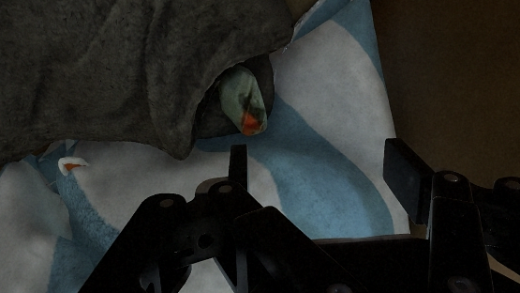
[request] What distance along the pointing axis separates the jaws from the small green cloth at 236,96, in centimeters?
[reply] 13.8 centimeters
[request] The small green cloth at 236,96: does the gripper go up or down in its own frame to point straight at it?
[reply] down
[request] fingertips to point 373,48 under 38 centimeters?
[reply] yes
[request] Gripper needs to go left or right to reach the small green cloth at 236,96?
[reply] left
